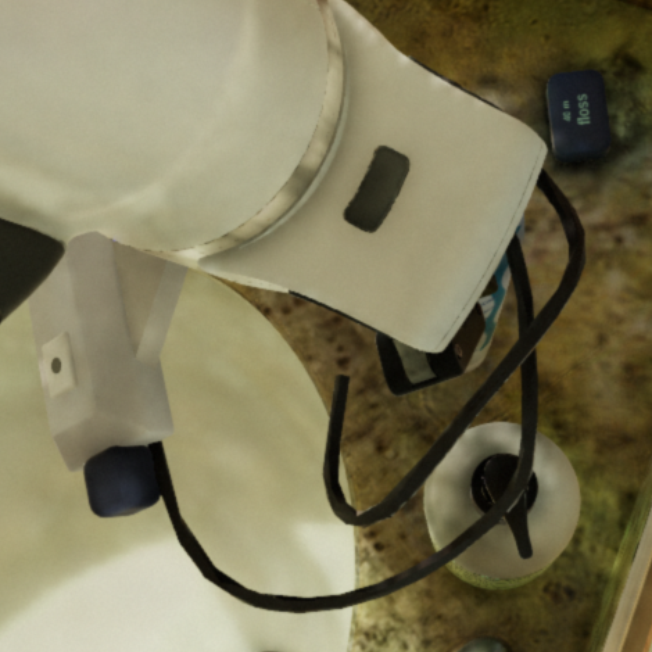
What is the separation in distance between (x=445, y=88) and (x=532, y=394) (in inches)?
3.40

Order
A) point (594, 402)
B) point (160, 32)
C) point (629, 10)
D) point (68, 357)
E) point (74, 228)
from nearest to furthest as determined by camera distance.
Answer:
1. point (160, 32)
2. point (74, 228)
3. point (68, 357)
4. point (594, 402)
5. point (629, 10)

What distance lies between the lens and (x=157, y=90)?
251mm

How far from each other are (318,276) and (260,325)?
0.43m

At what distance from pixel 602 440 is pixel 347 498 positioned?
0.20 m

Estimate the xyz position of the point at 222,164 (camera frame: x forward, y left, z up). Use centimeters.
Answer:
(28.9, 2.4, 3.8)

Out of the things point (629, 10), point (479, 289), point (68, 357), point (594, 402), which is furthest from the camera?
point (629, 10)

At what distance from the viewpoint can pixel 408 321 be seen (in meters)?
0.31

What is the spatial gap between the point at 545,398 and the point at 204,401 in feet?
0.79

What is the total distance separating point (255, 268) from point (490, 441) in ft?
0.73

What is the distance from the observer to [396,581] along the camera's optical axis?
0.36 meters

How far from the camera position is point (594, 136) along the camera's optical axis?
66.1 centimetres

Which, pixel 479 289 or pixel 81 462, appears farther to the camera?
pixel 81 462

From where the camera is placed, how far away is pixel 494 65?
2.284 feet

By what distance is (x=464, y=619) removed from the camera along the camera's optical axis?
2.032 feet

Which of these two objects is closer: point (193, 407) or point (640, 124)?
point (640, 124)

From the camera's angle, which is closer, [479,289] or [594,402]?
[479,289]

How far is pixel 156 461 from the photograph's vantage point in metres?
0.38

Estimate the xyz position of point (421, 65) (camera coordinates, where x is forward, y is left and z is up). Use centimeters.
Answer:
(31.5, -2.4, 6.7)

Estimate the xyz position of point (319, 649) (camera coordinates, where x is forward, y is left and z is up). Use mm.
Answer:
(775, 4, -205)

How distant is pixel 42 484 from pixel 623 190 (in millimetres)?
402

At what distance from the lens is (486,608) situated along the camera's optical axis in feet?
2.03

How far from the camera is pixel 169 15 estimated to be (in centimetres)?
24.5
